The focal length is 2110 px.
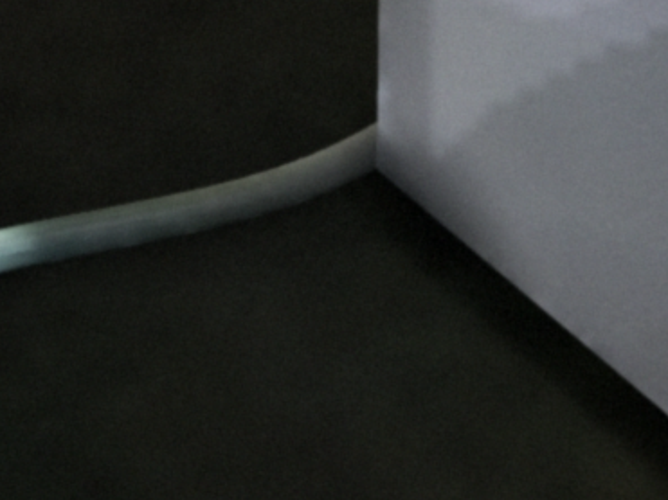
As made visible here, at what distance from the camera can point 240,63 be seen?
1.781ft

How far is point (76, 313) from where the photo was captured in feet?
1.619

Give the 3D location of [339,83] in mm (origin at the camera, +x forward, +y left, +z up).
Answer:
(538, -1, 42)

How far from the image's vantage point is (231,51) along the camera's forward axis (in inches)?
21.48

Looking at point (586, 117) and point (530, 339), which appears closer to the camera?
point (586, 117)

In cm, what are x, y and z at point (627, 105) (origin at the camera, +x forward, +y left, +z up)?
(38.8, -5.4, 2.7)

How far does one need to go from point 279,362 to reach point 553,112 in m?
0.107

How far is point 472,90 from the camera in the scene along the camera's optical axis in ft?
1.404

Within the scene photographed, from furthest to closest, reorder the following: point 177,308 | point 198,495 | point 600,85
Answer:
1. point 177,308
2. point 198,495
3. point 600,85

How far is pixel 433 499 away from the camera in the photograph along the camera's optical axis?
46.2cm

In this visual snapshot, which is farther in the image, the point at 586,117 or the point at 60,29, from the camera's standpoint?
the point at 60,29

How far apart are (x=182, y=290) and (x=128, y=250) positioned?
0.059 feet

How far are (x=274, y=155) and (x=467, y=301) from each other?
0.065m

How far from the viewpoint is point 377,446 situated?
18.51 inches

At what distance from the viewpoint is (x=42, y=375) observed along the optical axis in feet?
1.584

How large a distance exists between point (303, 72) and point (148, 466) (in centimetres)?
12.3

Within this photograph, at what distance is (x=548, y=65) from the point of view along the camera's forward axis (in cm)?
40.1

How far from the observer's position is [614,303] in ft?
1.410

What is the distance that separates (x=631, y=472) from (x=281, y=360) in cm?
8.3

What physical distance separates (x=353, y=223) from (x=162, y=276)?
48mm

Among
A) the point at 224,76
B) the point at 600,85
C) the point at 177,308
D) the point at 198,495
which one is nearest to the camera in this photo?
the point at 600,85

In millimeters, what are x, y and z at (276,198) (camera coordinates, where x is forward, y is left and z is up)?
(508, 14, 12)
